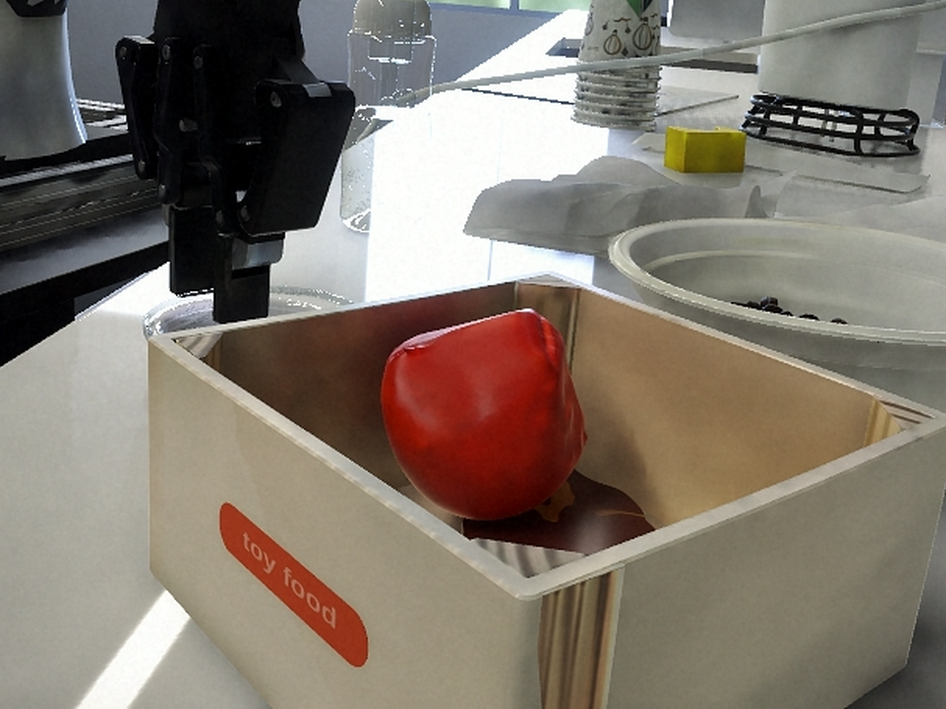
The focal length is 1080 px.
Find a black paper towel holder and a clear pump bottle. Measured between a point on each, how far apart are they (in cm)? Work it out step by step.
Black paper towel holder: at (772, 106), depth: about 103.8 cm
Clear pump bottle: at (373, 156), depth: about 59.5 cm
Offset in the image plane: about 37.0 cm
Depth offset = 103.8 - 59.5 = 44.3 cm
Straight-line distance = sqrt(offset in the image plane^2 + depth offset^2) = sqrt(37.0^2 + 44.3^2) = 57.7 cm
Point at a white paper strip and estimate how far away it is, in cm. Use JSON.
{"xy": [809, 170], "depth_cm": 88.7}
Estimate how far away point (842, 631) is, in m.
0.226
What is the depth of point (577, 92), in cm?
108.0
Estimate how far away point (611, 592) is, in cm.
16.9
